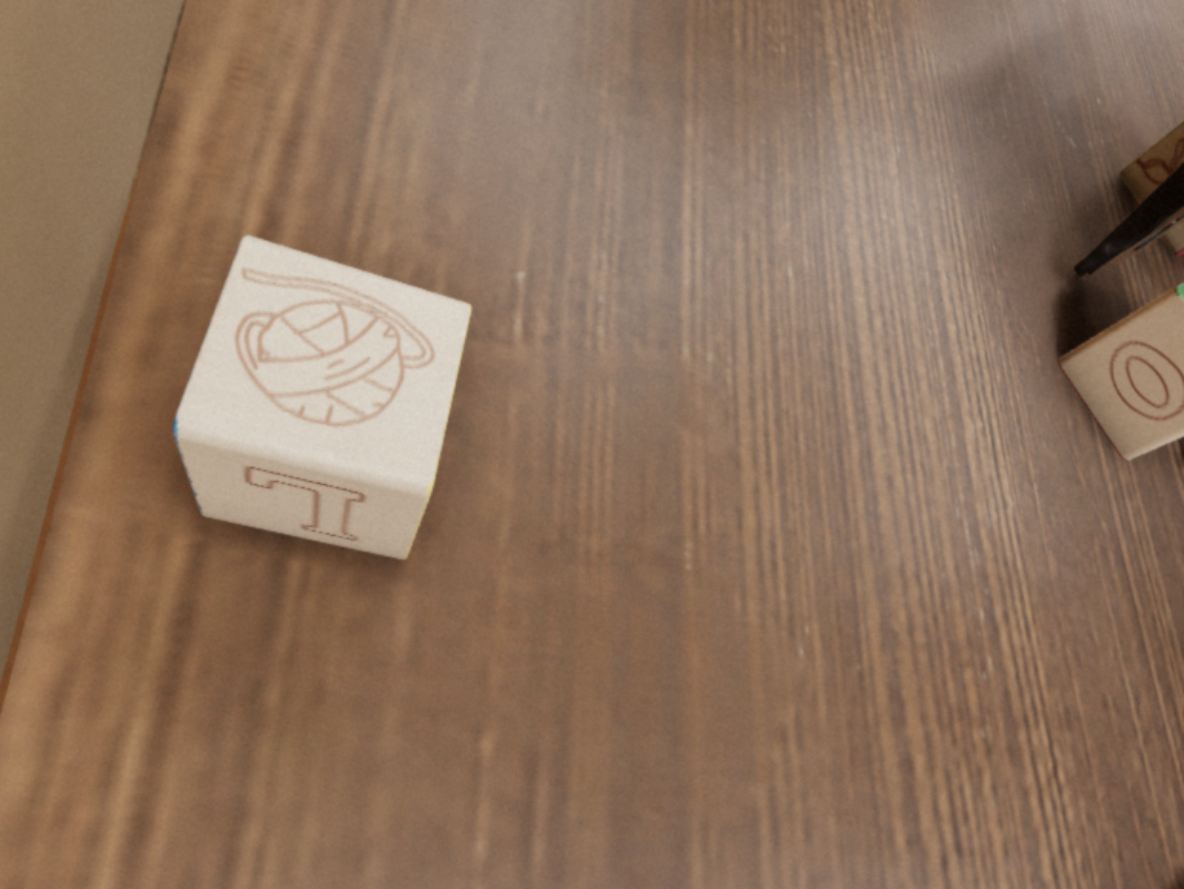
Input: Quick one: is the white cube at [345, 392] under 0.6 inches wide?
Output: No.
